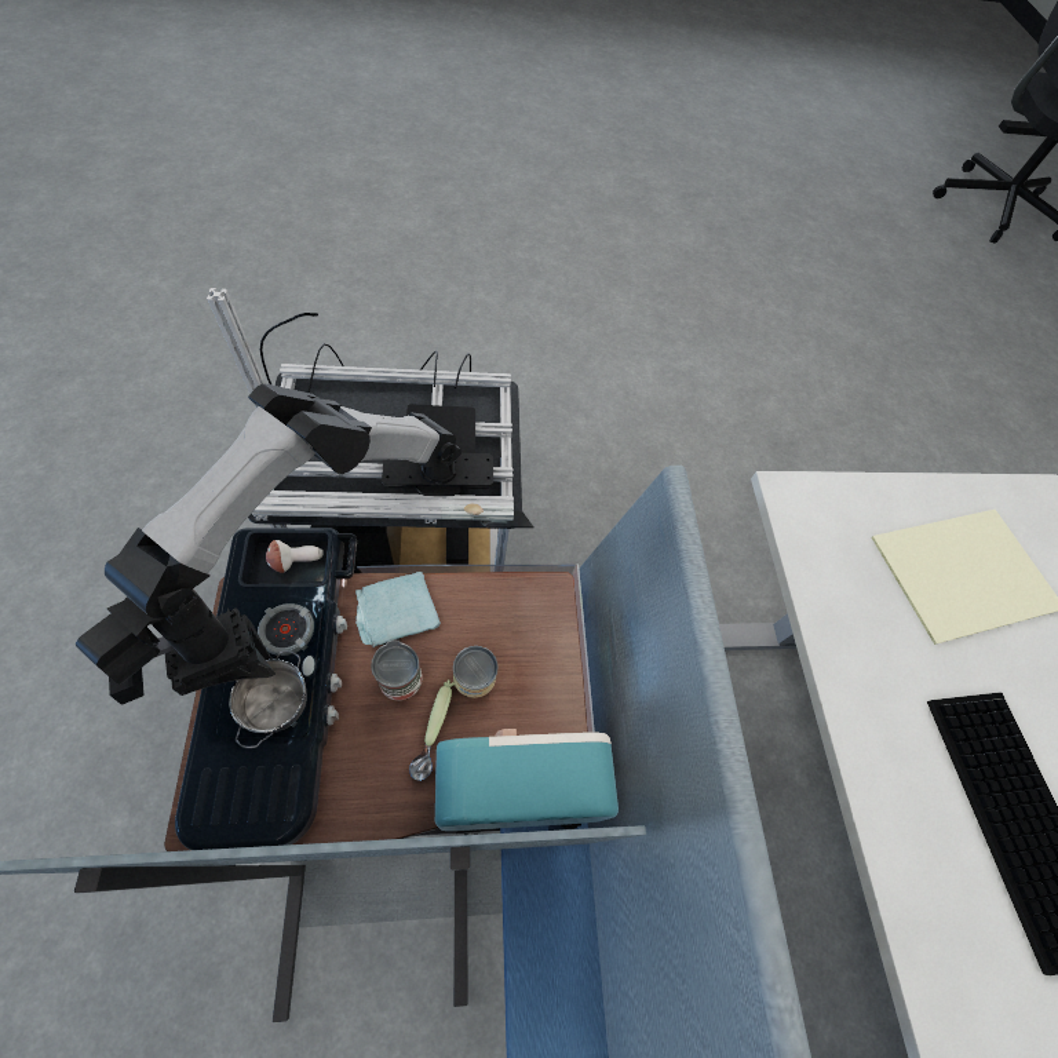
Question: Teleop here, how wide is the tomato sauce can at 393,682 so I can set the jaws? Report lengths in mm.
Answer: 64

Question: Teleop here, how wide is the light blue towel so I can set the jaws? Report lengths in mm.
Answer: 122

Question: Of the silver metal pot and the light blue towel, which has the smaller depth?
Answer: silver metal pot

